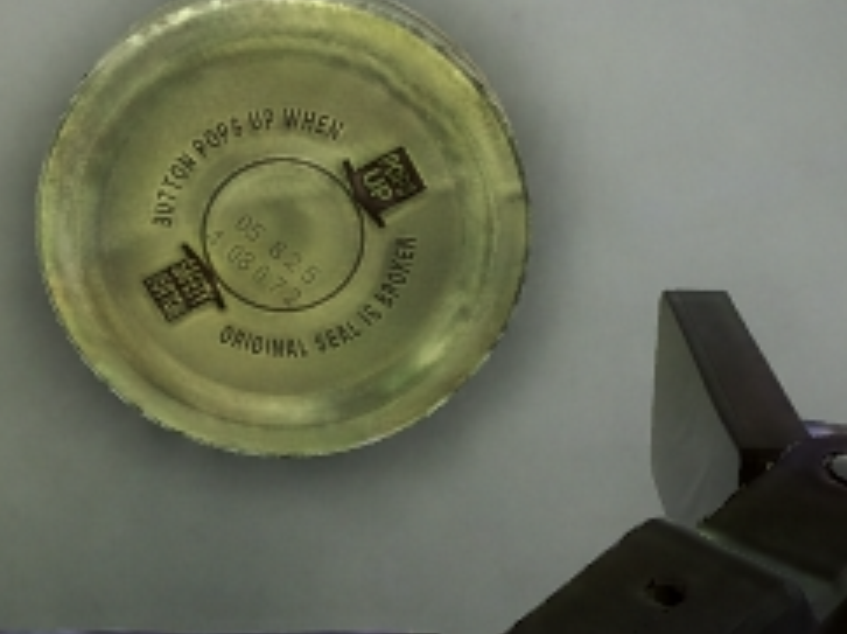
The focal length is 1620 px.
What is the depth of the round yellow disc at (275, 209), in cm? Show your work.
Actual span ≈ 6.6 cm
Endpoints: (112, 45), (458, 392)
Span in the image = √((458 − 112)² + (392 − 45)²) = 490 px
Distance from the camera = focal length × actual span ÷ span in the image = 1620 × 6.6 ÷ 490 = 21.8 cm
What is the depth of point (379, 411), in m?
0.22
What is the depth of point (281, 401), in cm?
22.0
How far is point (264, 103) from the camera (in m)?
0.21
